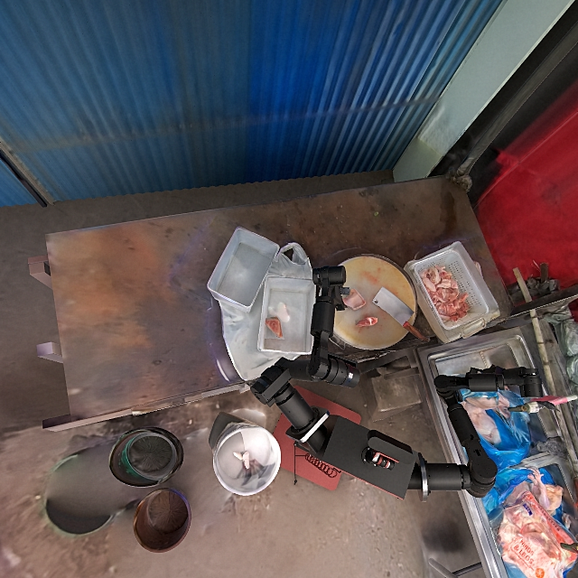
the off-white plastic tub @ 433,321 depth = 1.77m
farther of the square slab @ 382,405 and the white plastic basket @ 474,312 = The square slab
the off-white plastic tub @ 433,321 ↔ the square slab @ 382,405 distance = 0.84m
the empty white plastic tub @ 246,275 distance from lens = 1.80m
